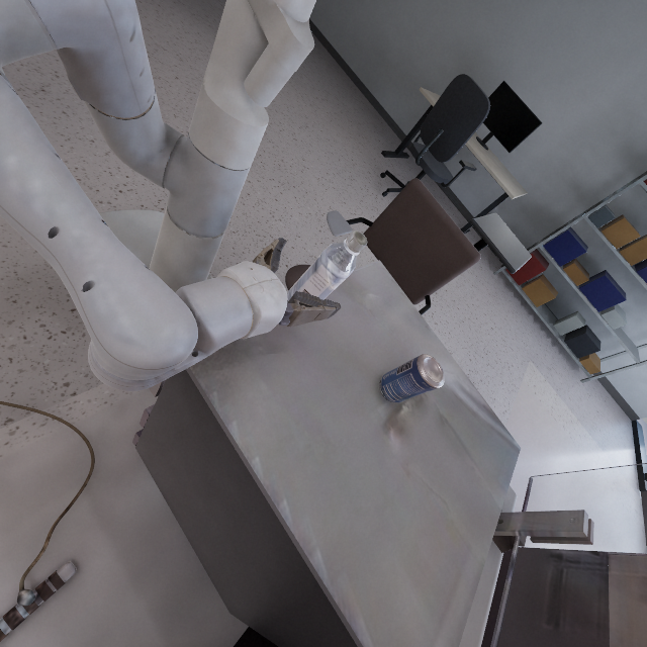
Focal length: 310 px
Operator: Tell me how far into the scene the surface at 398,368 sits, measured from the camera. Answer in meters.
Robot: 0.598 m
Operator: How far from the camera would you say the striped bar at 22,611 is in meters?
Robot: 0.772 m
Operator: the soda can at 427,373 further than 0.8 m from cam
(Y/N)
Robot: N
